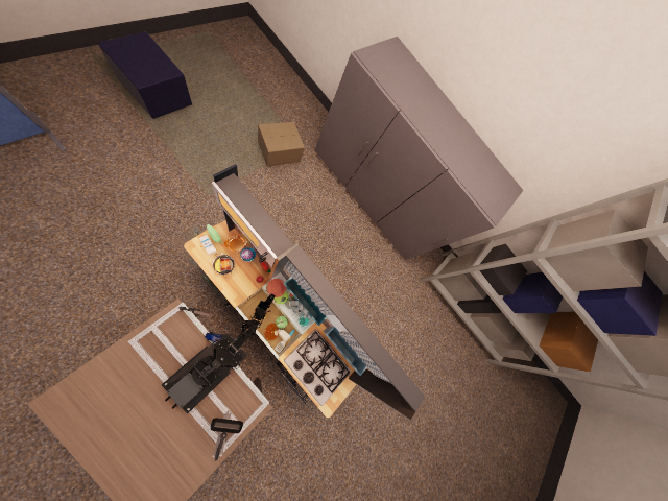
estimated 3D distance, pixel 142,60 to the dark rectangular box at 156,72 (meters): 0.1
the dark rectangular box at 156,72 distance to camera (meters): 1.6
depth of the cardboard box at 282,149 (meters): 1.8
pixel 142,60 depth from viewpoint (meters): 1.6
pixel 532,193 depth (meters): 1.5
